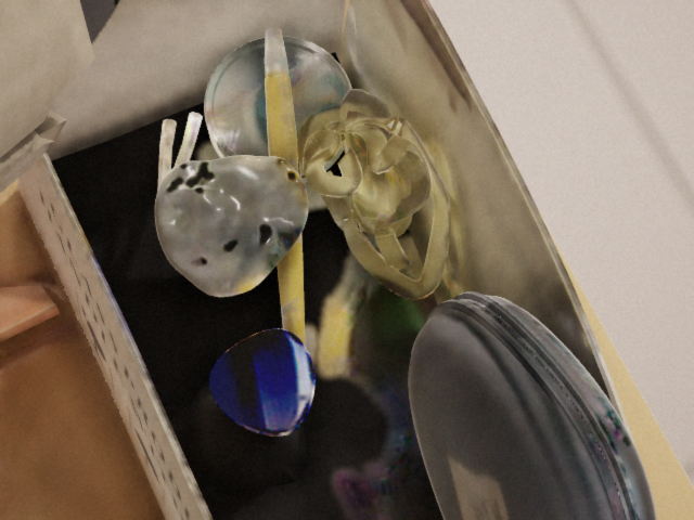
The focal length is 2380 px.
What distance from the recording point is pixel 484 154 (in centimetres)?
56.6

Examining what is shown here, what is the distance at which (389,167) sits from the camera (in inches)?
23.16

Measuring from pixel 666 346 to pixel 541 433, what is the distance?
2.987 ft

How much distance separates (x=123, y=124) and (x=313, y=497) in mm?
113

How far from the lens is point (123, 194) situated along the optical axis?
24.52 inches

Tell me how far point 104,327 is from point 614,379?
0.15m

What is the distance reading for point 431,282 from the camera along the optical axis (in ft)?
1.97

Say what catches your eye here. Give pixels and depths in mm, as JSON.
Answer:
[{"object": "grey translucent blob", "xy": [210, 226], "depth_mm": 588}, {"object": "translucent yellowish ornament", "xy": [381, 191], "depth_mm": 596}]

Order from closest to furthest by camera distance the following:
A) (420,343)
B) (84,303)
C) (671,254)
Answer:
(420,343) < (84,303) < (671,254)

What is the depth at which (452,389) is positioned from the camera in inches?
21.21

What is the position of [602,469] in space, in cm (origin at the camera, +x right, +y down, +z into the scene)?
(5.5, 4.5, 51.0)

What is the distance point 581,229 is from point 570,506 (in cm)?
92.4

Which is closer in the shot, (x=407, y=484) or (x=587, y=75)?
(x=407, y=484)

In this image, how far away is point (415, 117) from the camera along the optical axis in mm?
603

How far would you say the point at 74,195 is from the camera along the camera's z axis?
622 millimetres

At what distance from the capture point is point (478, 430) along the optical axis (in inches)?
20.98

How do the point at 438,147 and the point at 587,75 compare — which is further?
the point at 587,75

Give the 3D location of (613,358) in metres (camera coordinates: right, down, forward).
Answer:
(0.071, 0.026, 0.637)
